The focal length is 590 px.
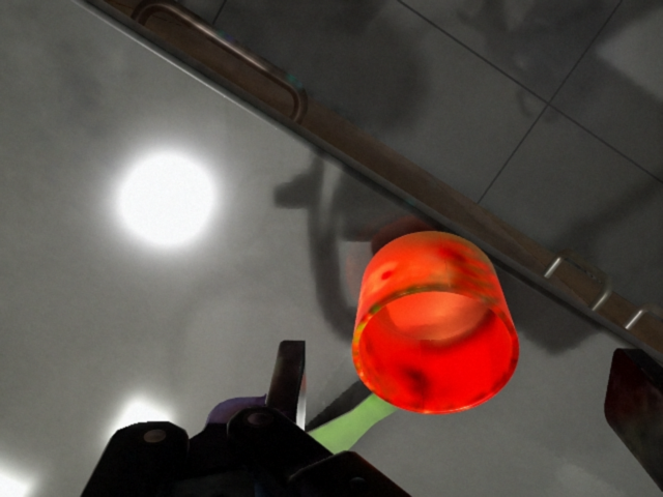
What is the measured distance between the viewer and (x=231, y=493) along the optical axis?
108 millimetres

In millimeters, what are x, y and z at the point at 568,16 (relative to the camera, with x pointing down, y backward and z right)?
(-424, -1069, 432)

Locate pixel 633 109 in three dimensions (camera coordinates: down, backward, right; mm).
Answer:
(-265, -1115, 575)

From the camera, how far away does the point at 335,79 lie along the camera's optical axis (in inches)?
43.27

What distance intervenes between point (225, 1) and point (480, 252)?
0.985 m

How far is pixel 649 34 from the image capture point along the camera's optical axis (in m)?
1.078

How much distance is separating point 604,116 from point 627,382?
1.107m

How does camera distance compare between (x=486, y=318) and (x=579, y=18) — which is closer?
(x=486, y=318)

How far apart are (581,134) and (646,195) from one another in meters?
0.187

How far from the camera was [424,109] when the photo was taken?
3.657ft

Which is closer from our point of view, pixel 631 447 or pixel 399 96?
pixel 631 447

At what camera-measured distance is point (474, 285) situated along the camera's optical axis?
0.628ft

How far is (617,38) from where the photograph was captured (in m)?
1.080

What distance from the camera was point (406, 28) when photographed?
107.4 centimetres

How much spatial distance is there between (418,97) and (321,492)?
1084mm

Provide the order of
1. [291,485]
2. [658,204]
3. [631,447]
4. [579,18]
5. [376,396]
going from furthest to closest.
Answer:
[658,204] > [579,18] > [376,396] > [631,447] > [291,485]

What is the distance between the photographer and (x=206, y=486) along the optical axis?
0.347ft
